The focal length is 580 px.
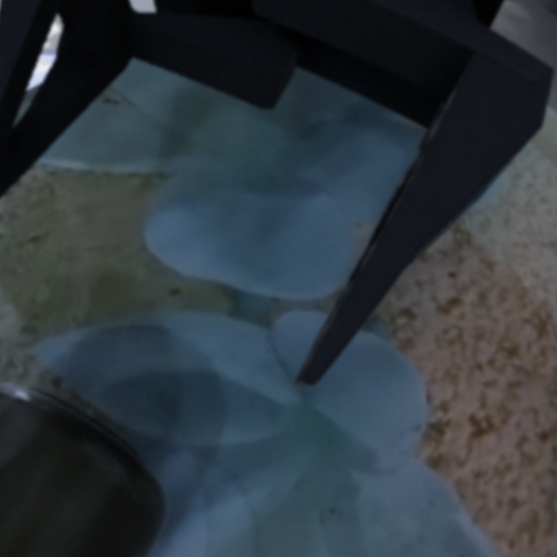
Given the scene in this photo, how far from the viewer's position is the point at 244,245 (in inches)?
9.68

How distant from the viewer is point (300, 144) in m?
0.287

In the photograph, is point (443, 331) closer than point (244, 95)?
No

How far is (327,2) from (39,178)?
0.170m

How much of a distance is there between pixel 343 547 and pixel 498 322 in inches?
4.98

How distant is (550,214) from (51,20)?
27.8 centimetres

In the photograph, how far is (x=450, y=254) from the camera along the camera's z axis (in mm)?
271

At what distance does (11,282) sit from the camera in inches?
8.34

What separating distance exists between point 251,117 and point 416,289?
0.119 meters

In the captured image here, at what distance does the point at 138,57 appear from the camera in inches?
7.09

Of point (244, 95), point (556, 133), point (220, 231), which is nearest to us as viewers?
point (244, 95)

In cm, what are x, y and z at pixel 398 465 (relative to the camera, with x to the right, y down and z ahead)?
(4.8, 6.9, 21.1)

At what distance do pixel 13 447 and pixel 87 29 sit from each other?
0.114 m

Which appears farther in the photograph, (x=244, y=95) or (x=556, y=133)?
(x=556, y=133)

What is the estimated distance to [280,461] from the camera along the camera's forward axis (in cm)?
20.1

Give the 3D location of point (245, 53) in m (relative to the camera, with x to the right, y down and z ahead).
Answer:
(-0.007, -0.066, 0.162)

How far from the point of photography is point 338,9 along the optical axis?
0.401 feet

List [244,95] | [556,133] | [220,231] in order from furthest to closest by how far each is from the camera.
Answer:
[556,133] > [220,231] > [244,95]

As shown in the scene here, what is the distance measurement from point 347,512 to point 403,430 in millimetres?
40

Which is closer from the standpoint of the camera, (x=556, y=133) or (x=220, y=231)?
(x=220, y=231)

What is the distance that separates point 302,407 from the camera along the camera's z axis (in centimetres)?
21.4

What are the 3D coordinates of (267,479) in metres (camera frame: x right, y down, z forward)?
(-0.002, 0.070, 0.196)

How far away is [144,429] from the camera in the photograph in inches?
7.68
